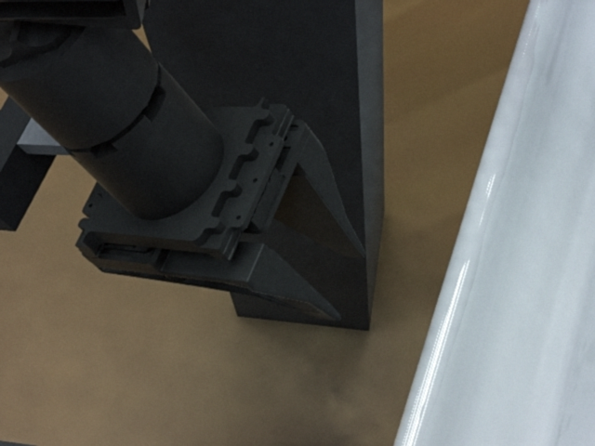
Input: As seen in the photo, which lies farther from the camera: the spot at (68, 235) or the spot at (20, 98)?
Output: the spot at (68, 235)
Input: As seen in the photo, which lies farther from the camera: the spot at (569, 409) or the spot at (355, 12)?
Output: the spot at (355, 12)
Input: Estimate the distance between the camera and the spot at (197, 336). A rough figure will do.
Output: 1.3 meters
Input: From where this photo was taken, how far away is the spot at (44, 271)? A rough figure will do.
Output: 1.3 meters
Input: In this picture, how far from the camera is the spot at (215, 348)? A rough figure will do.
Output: 1.3 meters
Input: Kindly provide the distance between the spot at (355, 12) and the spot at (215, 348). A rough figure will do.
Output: 0.6 meters
